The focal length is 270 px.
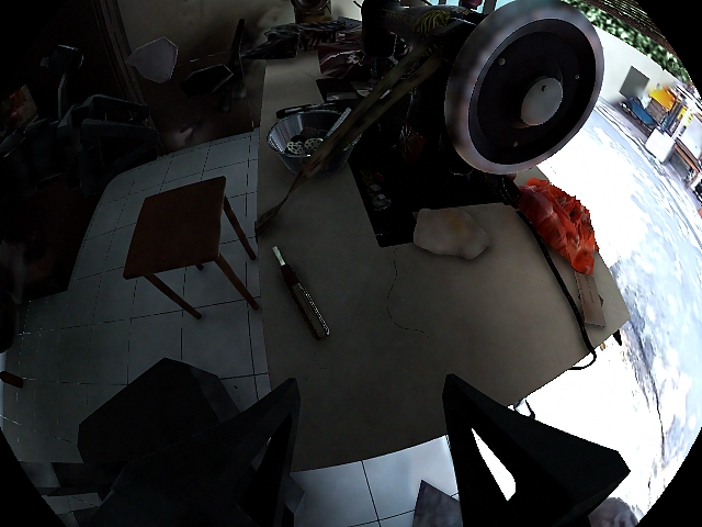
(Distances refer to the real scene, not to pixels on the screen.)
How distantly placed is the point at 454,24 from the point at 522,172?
0.273m

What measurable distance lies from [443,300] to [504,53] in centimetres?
17.7

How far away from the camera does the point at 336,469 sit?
2.238ft

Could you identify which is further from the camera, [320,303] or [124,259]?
[124,259]

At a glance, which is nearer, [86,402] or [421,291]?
[421,291]

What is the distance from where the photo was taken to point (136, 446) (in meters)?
0.449

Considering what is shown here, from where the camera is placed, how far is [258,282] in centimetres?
102.6

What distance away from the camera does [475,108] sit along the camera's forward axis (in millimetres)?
125

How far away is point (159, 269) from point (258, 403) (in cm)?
64.1

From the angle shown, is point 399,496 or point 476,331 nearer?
point 476,331

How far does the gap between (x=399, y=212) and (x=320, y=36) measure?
23.90 inches

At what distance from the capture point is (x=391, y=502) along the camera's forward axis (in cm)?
61.9

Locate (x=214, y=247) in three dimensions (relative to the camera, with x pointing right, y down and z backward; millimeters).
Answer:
(-320, -37, -569)

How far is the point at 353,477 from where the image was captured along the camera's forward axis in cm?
66.9

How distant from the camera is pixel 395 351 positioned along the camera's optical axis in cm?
17.9

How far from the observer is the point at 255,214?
1213 mm

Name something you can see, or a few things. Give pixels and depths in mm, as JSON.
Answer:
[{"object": "beige measuring tape", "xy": [350, 131], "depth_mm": 174}, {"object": "hand wheel", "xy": [535, 105], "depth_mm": 116}, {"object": "amber handled screwdriver", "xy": [317, 323], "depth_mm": 176}, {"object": "stool", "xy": [190, 225], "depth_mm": 602}]

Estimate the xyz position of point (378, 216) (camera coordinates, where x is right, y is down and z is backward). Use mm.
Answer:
(26, -43, -243)
